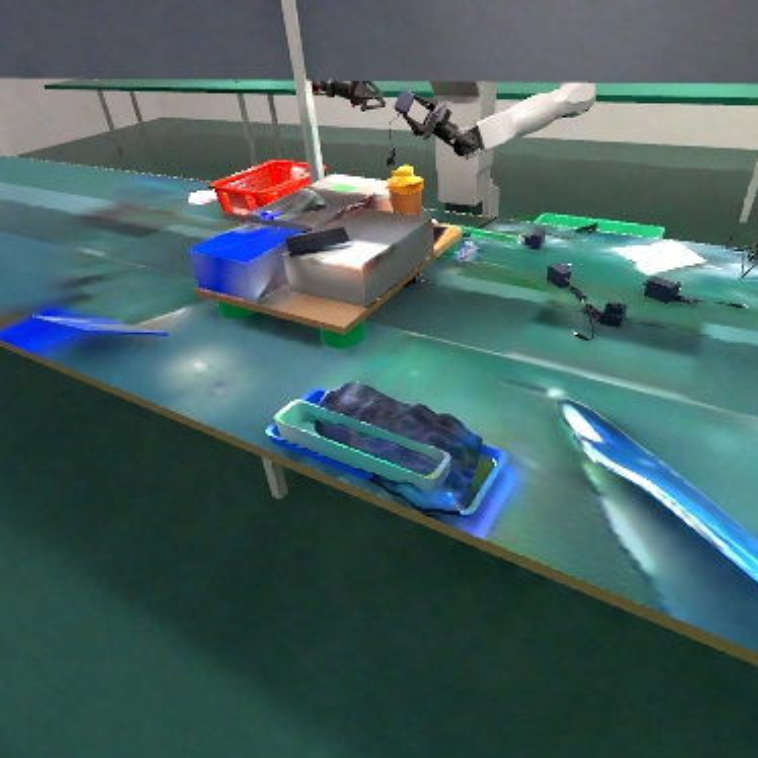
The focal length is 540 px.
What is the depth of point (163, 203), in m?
2.14
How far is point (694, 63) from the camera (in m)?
1.02
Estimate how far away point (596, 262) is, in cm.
144.6
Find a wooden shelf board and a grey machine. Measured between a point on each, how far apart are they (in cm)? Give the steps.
Wooden shelf board: at (290, 305), depth ~ 120.8 cm
Grey machine: at (367, 274), depth ~ 113.0 cm
Offset across the image ~ 18.2 cm
Depth offset = 120.8 - 113.0 = 7.8 cm
Distance = sqrt(offset across the image**2 + depth offset**2) = sqrt(18.2**2 + 7.8**2) = 19.8 cm
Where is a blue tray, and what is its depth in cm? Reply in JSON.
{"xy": [459, 501], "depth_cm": 79.4}
